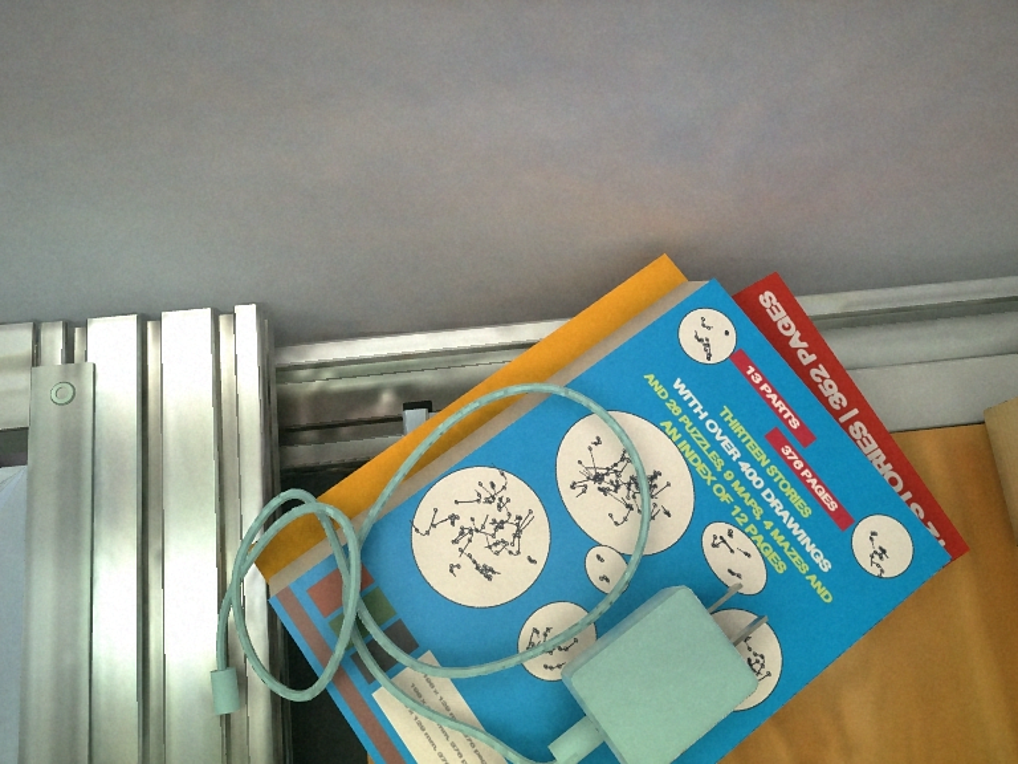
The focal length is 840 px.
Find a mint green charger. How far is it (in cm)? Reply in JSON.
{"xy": [642, 693], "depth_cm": 25.1}
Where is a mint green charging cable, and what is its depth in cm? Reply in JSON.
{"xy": [569, 744], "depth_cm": 25.7}
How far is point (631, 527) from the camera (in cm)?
29.1
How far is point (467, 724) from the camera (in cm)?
26.9
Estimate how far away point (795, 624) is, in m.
0.285
